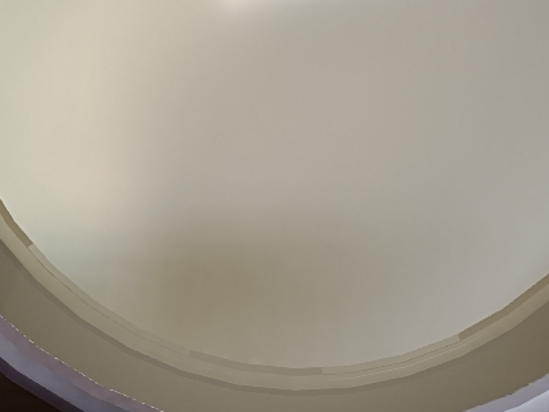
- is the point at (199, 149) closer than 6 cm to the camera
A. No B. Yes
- B. Yes
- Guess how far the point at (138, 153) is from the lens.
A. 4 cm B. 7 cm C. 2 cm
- A. 4 cm
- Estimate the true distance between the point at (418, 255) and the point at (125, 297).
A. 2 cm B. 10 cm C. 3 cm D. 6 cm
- A. 2 cm
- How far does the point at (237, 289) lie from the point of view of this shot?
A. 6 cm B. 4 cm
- B. 4 cm
